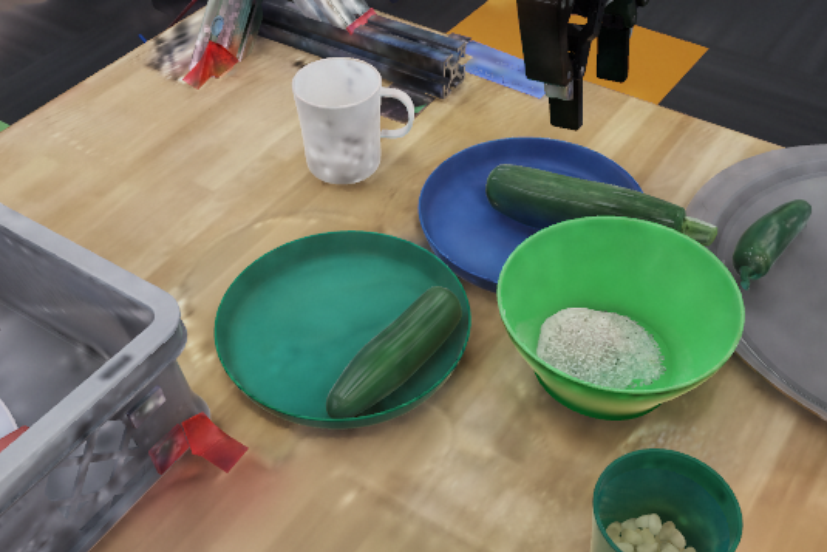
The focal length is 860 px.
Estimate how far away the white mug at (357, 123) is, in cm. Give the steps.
Actual size ≈ 10.0 cm
Opposite edges: (344, 57), (368, 177)
Size in the image = sqrt((368 - 344)^2 + (177 - 57)^2) = 122 px
Distance = focal length * actual size / size in the image = 860 * 10.0 / 122 = 70.5 cm
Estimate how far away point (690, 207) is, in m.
0.70
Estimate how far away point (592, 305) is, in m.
0.63
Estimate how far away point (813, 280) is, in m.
0.65
